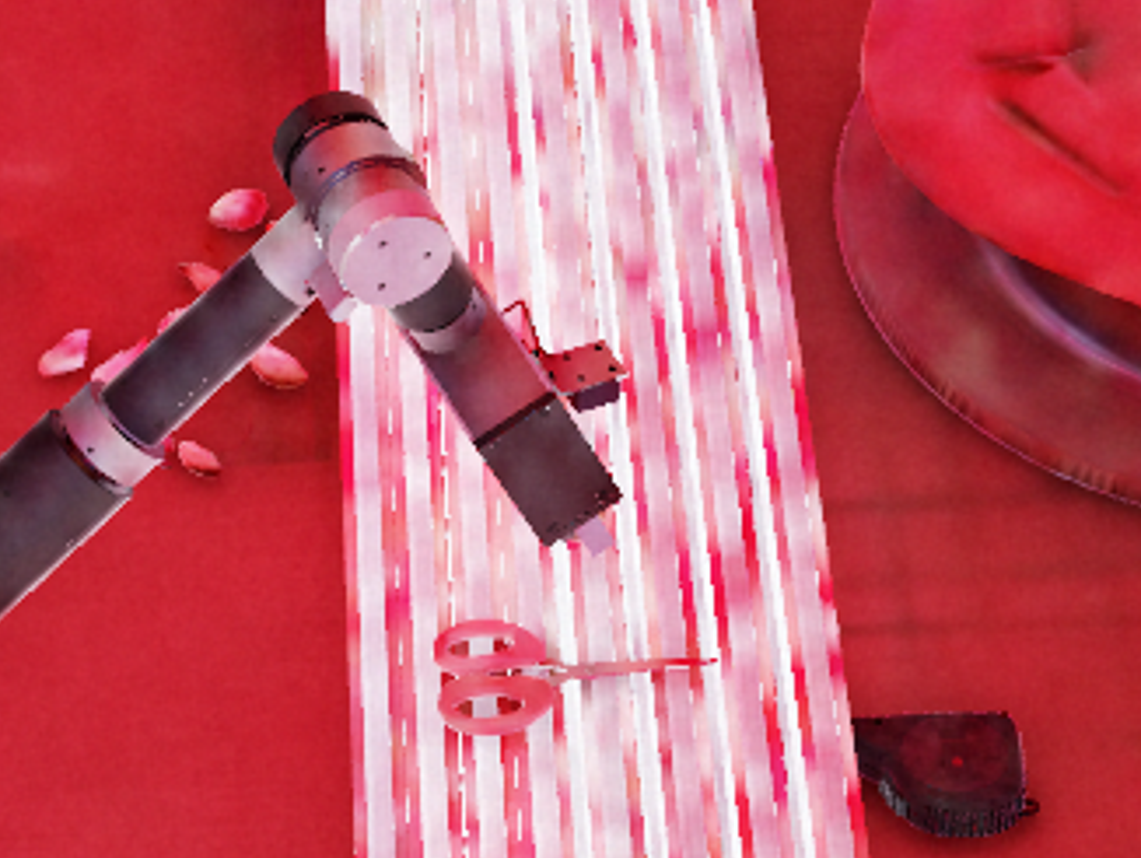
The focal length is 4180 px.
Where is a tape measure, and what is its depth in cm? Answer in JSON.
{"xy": [953, 768], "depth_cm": 197.9}
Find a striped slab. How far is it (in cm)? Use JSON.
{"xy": [498, 71], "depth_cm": 233.8}
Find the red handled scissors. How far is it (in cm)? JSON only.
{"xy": [470, 681], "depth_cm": 200.7}
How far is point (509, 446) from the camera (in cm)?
186.7
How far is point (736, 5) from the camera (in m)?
2.368
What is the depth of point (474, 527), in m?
2.104
